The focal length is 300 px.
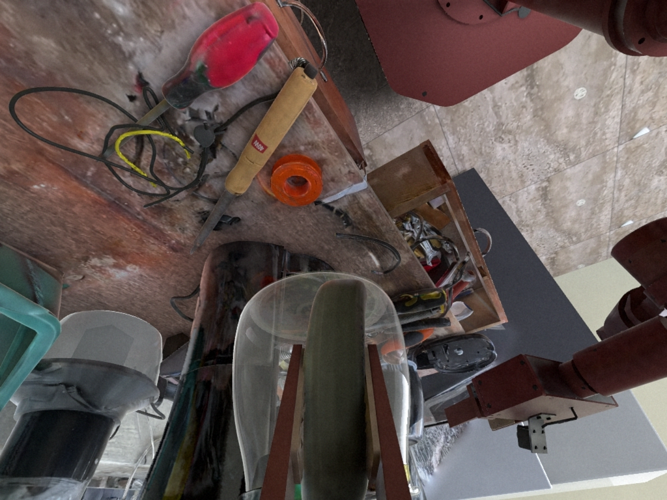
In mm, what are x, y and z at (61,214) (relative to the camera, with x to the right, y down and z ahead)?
(-296, -39, 331)

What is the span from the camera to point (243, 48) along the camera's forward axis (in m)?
0.203

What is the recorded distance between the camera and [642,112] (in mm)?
1159

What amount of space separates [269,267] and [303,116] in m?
0.175

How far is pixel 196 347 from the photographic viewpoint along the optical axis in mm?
305

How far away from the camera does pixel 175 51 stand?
0.231 m

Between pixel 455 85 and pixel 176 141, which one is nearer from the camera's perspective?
pixel 176 141

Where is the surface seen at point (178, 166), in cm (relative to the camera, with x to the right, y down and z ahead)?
(-15.3, -8.2, 30.0)

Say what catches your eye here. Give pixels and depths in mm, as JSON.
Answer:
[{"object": "soldering iron", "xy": [255, 160], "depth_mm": 276}, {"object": "orange spool", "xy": [288, 164], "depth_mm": 287}, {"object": "screwdriver", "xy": [235, 45], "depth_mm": 201}]

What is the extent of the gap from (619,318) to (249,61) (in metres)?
0.481

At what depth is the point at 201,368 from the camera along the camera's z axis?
284mm

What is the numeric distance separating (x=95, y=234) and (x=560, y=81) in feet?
4.567

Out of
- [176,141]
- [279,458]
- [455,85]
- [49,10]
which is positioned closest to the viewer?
[279,458]

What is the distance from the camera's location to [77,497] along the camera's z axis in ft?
1.206

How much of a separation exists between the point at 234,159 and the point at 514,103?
118.2cm

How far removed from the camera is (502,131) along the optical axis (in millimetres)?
1175

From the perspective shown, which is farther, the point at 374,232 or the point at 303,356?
the point at 374,232

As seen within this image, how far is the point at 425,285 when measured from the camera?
0.480m
